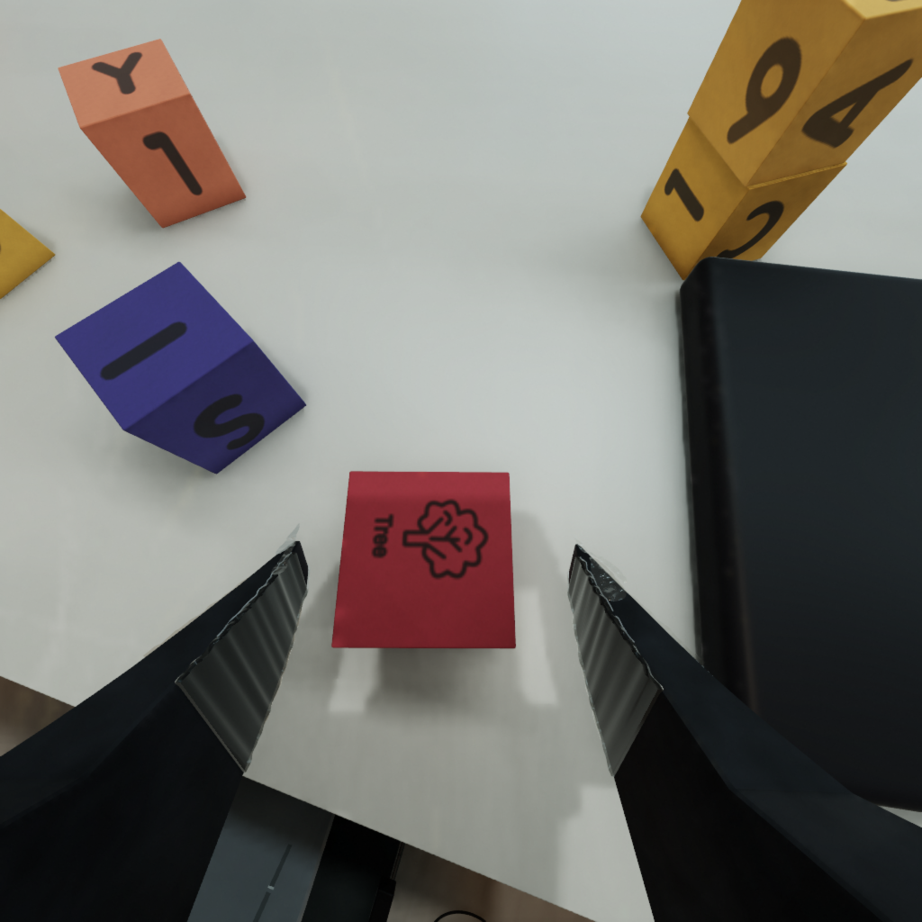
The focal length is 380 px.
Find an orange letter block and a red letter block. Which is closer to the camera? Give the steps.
Orange letter block: at (190, 162), depth ≈ 19.4 cm
Red letter block: at (416, 552), depth ≈ 10.8 cm
Depths: 10.8 < 19.4
Closer: red letter block
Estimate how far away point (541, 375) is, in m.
0.184
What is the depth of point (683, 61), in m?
0.266
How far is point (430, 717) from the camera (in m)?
0.138
